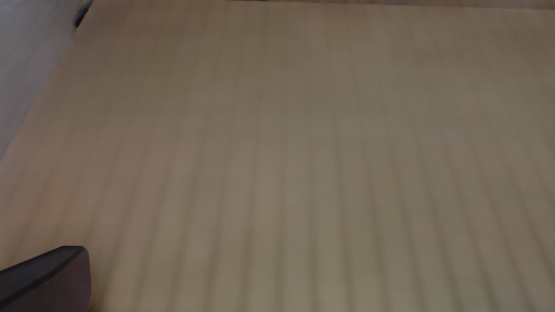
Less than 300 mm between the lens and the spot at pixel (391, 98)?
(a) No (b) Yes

b

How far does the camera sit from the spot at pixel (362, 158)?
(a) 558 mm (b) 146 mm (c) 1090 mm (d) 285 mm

b

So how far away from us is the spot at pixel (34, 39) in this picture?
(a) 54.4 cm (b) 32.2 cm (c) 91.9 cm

b

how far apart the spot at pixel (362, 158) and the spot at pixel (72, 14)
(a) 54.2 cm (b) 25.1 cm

b

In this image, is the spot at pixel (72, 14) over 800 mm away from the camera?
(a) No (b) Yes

a

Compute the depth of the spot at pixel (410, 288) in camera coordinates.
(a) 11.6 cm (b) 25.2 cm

a

